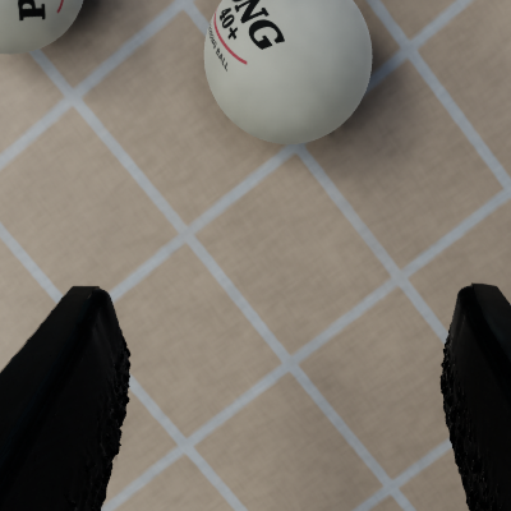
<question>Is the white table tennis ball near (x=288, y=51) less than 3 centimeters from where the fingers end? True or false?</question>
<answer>False</answer>
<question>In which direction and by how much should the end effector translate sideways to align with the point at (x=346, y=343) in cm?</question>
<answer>1.5 right</answer>
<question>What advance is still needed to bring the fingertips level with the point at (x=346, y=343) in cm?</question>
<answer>4.4</answer>
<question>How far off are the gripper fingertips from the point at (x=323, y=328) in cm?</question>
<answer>7.3</answer>
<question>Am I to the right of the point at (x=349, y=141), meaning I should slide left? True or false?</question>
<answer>False</answer>
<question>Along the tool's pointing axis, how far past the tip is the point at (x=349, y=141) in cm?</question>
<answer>7.7</answer>
